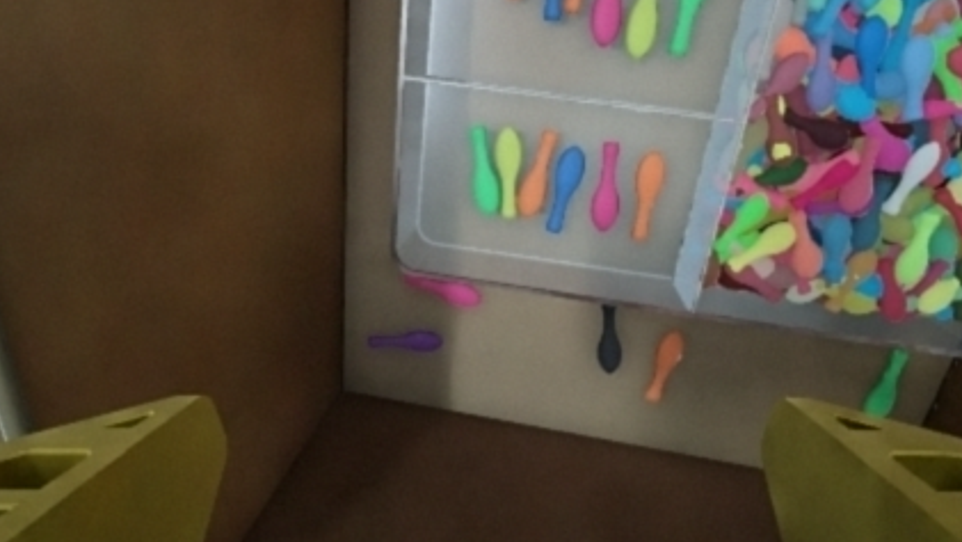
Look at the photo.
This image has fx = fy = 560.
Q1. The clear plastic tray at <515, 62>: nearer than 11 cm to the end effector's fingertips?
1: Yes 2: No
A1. 2

